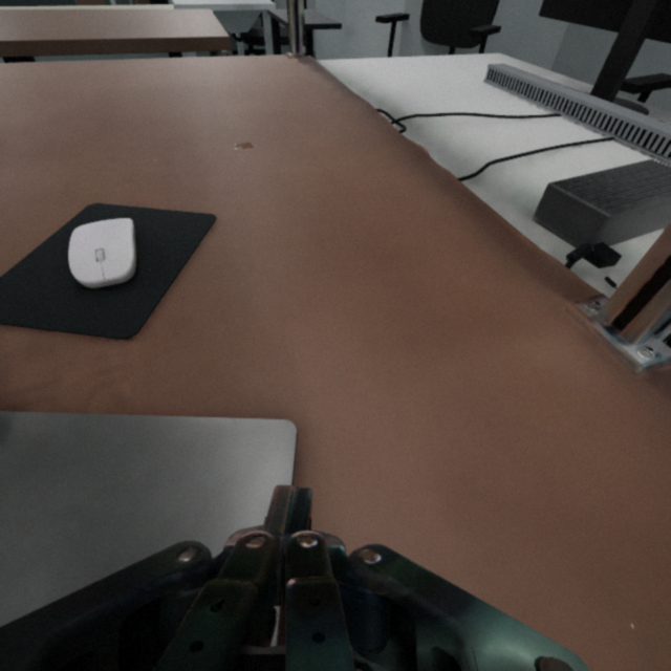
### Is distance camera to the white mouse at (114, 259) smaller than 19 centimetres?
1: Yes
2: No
2: No

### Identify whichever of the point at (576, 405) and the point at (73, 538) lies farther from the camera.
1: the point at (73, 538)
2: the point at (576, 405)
2: the point at (576, 405)

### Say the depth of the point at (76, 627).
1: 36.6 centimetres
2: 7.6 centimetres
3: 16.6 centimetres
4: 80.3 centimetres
2: 7.6 centimetres

